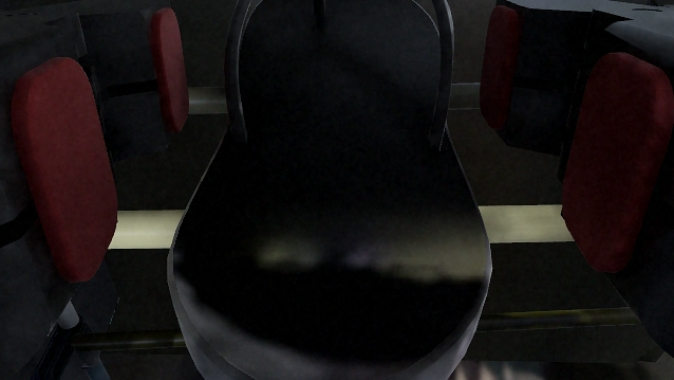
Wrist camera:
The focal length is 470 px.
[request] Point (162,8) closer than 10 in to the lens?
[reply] Yes.
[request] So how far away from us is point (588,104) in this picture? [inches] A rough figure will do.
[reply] 3 in.
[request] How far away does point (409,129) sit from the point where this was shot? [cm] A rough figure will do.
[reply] 15 cm.
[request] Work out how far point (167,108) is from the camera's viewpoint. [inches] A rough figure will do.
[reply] 5 in.
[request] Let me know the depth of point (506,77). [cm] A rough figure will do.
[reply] 13 cm.
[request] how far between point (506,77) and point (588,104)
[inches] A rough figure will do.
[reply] 2 in.
